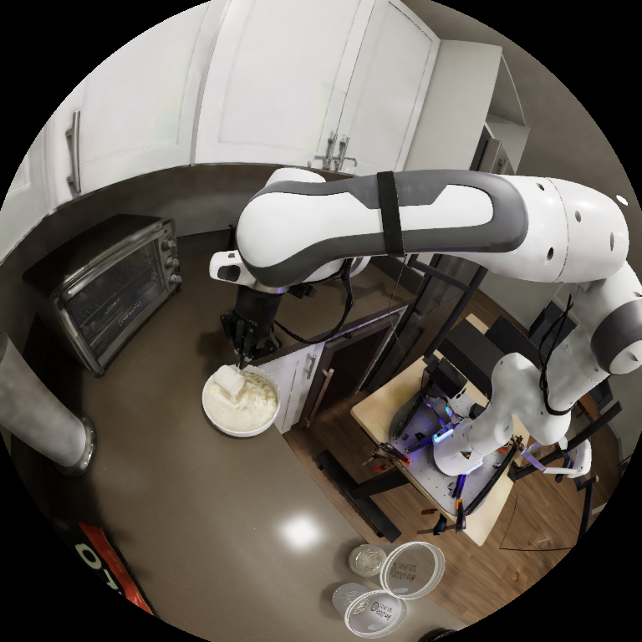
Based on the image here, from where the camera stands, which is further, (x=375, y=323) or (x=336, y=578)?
(x=375, y=323)

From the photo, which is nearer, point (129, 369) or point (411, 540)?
point (129, 369)

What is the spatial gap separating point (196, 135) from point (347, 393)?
59.13 inches

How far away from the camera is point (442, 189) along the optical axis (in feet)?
0.410

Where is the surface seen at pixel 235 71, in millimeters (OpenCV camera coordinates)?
(-219, -637, 319)

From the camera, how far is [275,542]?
28.3 centimetres

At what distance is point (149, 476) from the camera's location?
30.3cm

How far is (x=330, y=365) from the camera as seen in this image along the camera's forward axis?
0.981 meters

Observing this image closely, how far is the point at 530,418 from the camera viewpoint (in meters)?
0.320

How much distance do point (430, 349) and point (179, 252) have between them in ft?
3.783

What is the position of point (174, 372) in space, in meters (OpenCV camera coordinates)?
(-0.371, 0.130, 0.501)

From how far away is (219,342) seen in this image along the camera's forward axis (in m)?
0.611

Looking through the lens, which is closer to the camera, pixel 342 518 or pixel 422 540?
pixel 342 518

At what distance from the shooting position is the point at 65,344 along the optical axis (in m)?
0.340

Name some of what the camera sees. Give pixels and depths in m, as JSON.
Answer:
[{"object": "scoop", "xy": [225, 375], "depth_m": 0.417}, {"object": "white paper towel roll", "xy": [77, 424], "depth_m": 0.260}, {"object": "white bowl", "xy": [257, 431], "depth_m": 0.397}, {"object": "toaster oven", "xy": [96, 271], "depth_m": 0.308}, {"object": "clear shaker cup", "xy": [405, 562], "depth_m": 0.221}, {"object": "cabinet door", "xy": [387, 127], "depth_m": 0.695}]

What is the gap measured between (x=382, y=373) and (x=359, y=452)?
0.548 metres

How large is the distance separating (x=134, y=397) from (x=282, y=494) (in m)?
0.408

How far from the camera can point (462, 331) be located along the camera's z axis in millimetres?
1006
